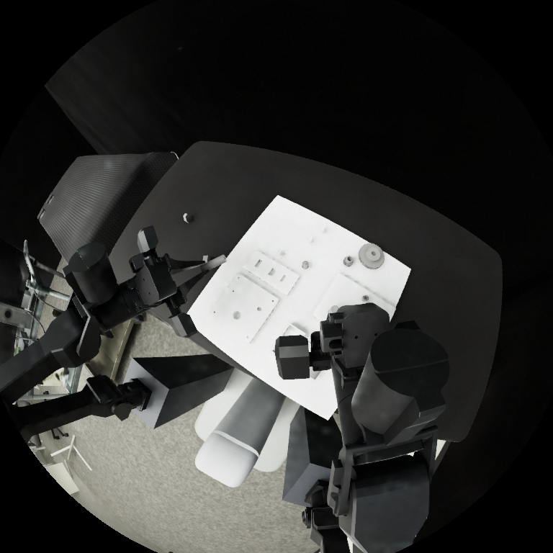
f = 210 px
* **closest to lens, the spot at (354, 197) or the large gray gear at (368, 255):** The large gray gear at (368, 255).
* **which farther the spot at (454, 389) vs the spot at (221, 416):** The spot at (221, 416).
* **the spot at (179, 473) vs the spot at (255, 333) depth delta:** 48.7 cm.
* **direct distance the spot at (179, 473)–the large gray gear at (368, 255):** 178.2 cm.
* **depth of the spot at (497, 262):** 39.5 cm.
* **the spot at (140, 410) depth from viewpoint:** 35.3 cm.
